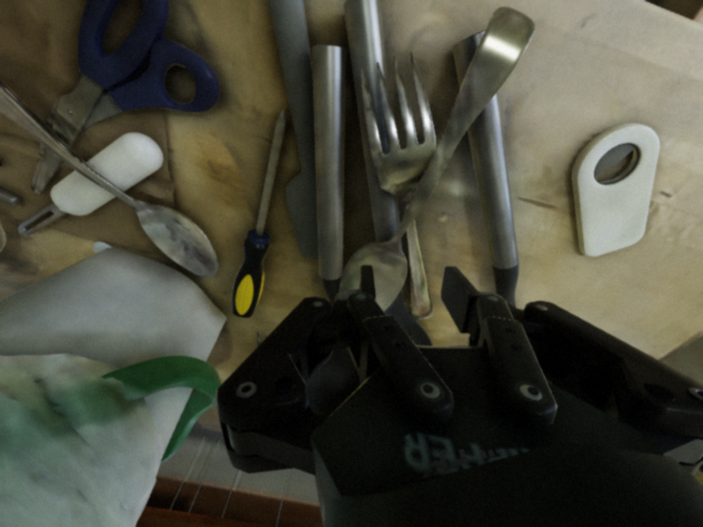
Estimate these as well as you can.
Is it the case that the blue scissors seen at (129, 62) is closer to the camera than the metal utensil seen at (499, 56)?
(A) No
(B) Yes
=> A
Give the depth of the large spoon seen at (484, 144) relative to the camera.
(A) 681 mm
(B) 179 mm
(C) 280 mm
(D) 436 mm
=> B
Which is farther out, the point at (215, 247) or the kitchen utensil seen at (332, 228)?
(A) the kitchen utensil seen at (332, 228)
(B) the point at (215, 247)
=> B
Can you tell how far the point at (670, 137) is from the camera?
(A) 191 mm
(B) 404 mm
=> A
